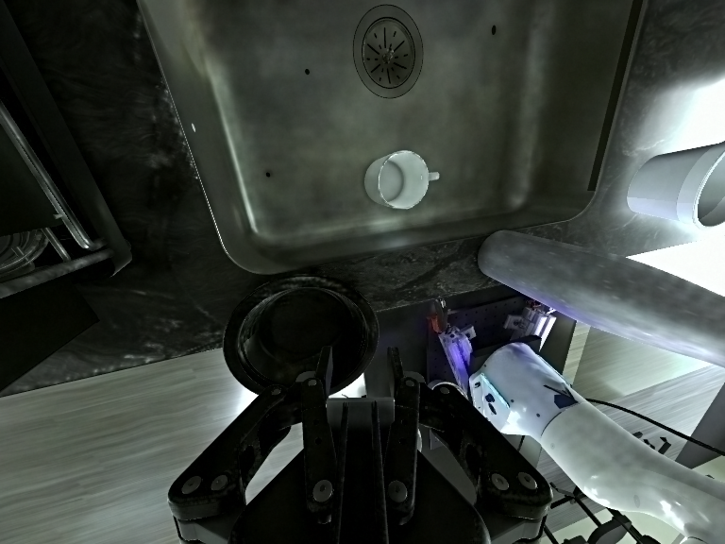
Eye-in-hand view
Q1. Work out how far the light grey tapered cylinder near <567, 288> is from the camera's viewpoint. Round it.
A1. About 9 inches.

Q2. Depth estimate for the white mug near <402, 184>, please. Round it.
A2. About 16 inches.

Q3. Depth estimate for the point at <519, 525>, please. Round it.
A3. About 3 inches.

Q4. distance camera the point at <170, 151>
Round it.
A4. About 9 inches.

